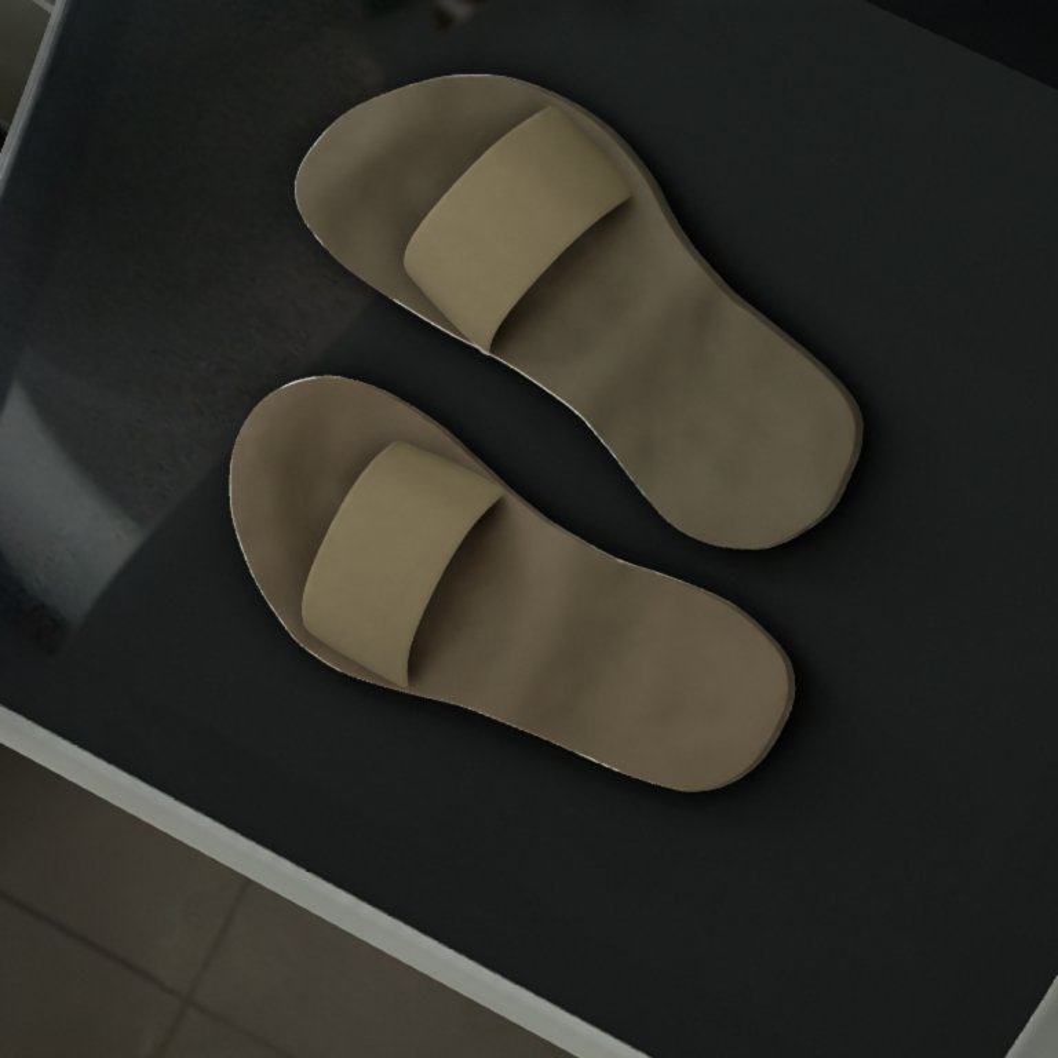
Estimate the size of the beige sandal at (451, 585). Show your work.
Real span ≈ 25.4 cm
Edges: (232, 450), (750, 770)
Span in the image = √((750 − 232)² + (770 − 450)²) = 609 px
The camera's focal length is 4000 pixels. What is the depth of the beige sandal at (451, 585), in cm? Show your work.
Depth = focal length × real span ÷ span in the image = 4000 × 25.4 ÷ 609 = 166.8 cm
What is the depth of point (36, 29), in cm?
270.9
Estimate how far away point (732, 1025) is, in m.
1.652
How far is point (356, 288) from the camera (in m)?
1.687
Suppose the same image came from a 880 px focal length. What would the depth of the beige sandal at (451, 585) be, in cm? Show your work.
Depth = focal length × real span ÷ span in the image = 880 × 25.4 ÷ 609 = 36.7 cm
